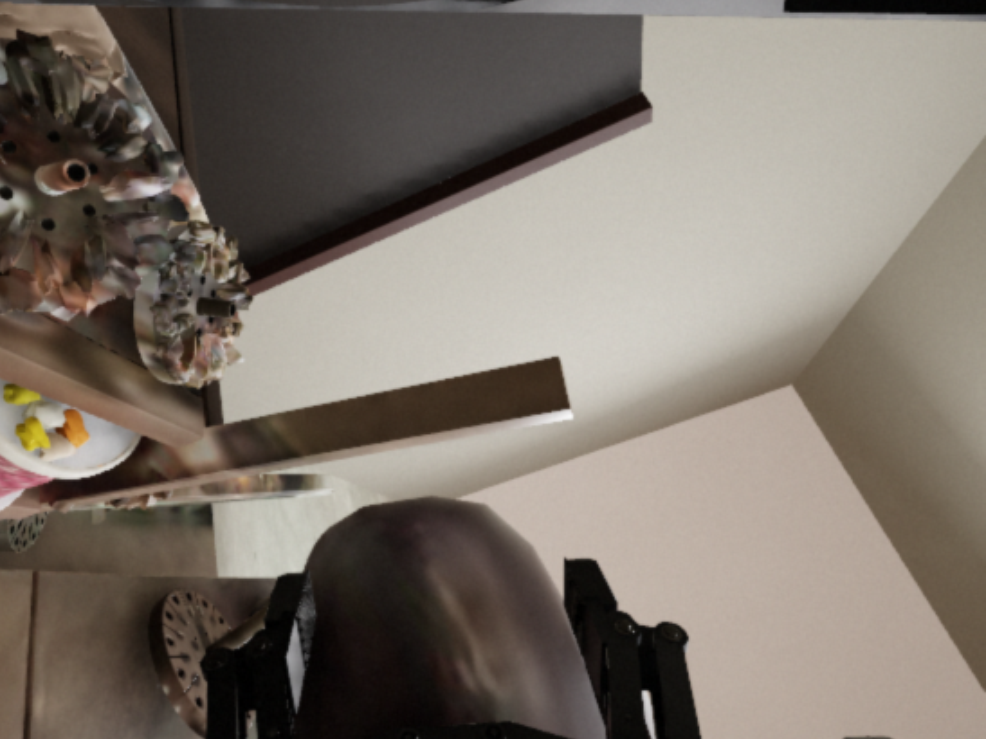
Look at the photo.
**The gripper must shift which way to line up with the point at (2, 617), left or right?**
left

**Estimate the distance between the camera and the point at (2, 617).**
approx. 40.5 cm

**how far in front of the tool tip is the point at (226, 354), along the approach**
approx. 22.3 cm

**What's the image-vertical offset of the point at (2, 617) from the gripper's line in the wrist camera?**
19.4 cm down

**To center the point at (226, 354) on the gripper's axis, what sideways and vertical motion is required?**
12.5 cm left / 1.3 cm down

